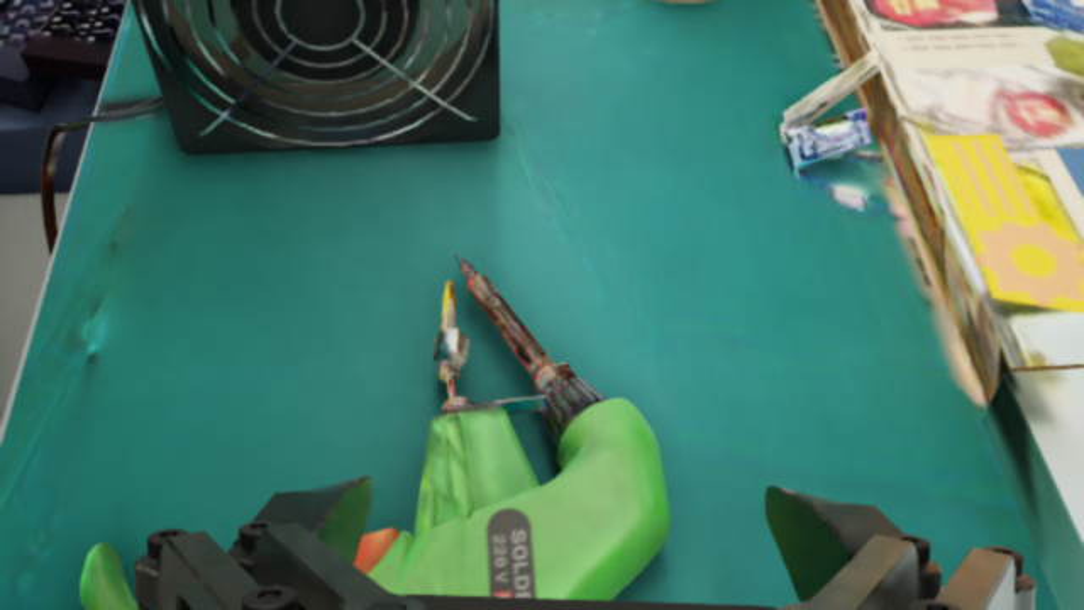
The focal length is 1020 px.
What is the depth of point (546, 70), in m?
0.421
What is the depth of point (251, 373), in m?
0.322
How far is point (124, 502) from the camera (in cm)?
29.3
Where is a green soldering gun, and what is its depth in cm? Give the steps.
Position in the image: (610, 529)
Endpoints: (430, 425), (667, 502)
Apparent span = √((667 − 430)² + (502 − 425)²) = 249 px
True span ≈ 7.0 cm
Depth = focal length × true span ÷ apparent span = 1020 × 7.0 ÷ 249 = 28.7 cm
